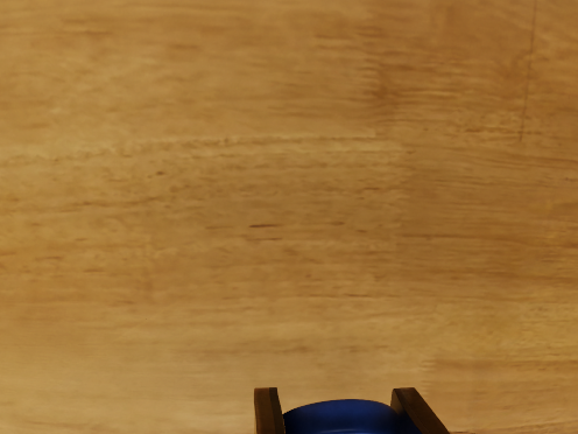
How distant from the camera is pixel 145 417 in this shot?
0.897 feet

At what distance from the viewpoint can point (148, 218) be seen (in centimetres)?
23.2

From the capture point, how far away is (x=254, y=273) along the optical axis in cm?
24.4

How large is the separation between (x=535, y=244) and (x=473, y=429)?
114 mm

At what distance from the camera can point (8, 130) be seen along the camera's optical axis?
0.214 m

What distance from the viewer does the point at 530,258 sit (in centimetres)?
24.6

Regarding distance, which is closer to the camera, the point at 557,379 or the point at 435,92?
the point at 435,92

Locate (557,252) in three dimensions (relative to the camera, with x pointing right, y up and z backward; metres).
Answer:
(0.127, -0.014, -0.246)

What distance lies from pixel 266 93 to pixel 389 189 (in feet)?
0.210

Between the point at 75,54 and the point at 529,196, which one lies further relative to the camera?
the point at 529,196

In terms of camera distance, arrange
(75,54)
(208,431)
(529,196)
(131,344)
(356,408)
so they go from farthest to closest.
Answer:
(208,431) > (131,344) > (529,196) > (75,54) > (356,408)

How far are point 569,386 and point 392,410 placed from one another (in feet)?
0.612

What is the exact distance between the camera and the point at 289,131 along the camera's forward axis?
0.725ft

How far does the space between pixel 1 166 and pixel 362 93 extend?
0.153 m

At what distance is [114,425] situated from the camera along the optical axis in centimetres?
27.5

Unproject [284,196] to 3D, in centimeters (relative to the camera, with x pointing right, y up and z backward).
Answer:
(-0.2, 0.8, -23.1)

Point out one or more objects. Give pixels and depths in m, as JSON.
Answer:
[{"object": "blue ring", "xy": [378, 427], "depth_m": 0.140}]

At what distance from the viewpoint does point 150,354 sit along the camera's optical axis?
0.258 metres
